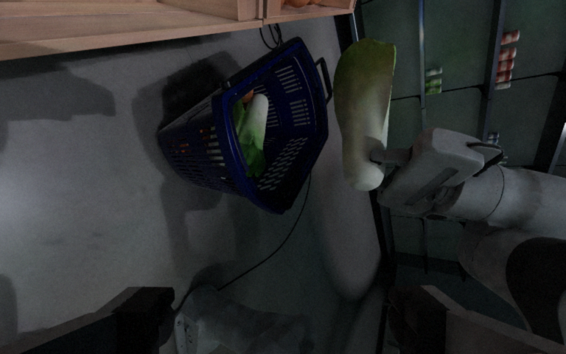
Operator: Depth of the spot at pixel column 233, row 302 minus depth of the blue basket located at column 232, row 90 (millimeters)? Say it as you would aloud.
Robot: Two hundred seventy-eight millimetres
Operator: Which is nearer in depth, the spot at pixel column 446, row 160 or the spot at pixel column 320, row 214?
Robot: The spot at pixel column 446, row 160
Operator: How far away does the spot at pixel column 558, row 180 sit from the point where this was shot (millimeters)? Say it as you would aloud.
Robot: Two hundred ninety-six millimetres
